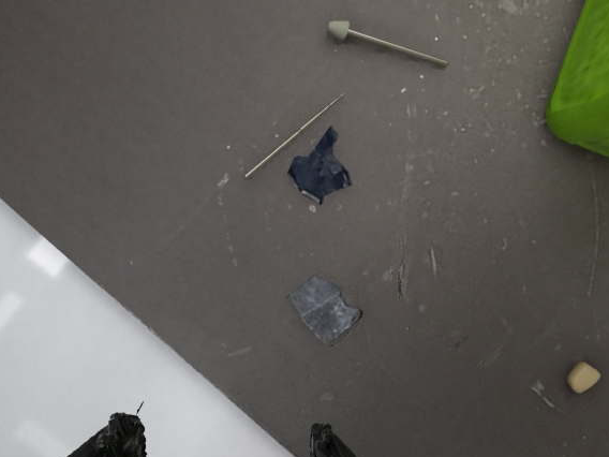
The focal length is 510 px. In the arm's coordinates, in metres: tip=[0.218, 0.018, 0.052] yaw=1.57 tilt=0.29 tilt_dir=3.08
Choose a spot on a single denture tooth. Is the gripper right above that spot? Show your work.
Single denture tooth: pixel (581, 374)
Going straight down, the gripper lands at: (233, 319)
Error right in the picture: about 0.133 m
Error up in the picture: about -0.009 m
Picture right, in the arm's axes = (cos(yaw), sin(yaw)) = (cos(1.57), sin(1.57)) = (0.001, 1.000)
Picture up, in the arm's axes = (-sin(yaw), cos(yaw)) = (-1.000, 0.001)
Move = error right * picture right + error up * picture up = 0.133 * (0.001, 1.000) + (-0.009) * (-1.000, 0.001) = (0.009, 0.133) m
Target = tip + move = (0.218, 0.018) + (0.009, 0.133) = (0.227, 0.151) m
Length of the move = sqrt(0.009^2 + 0.133^2) = 0.133 m
Lined up (within 0.02 m)? 0.133 >= 0.02, so no
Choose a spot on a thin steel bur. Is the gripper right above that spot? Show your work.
Thin steel bur: pixel (267, 159)
Going straight down, the gripper lands at: (233, 319)
Error right in the picture: about 0.006 m
Error up in the picture: about 0.059 m
Picture right, in the arm's axes = (cos(yaw), sin(yaw)) = (cos(1.57), sin(1.57)) = (0.001, 1.000)
Picture up, in the arm's axes = (-sin(yaw), cos(yaw)) = (-1.000, 0.001)
Move = error right * picture right + error up * picture up = 0.006 * (0.001, 1.000) + 0.059 * (-1.000, 0.001) = (-0.059, 0.006) m
Target = tip + move = (0.218, 0.018) + (-0.059, 0.006) = (0.159, 0.024) m
Length of the move = sqrt((-0.059)^2 + 0.006^2) = 0.059 m
Lined up (within 0.02 m)? 0.059 >= 0.02, so no
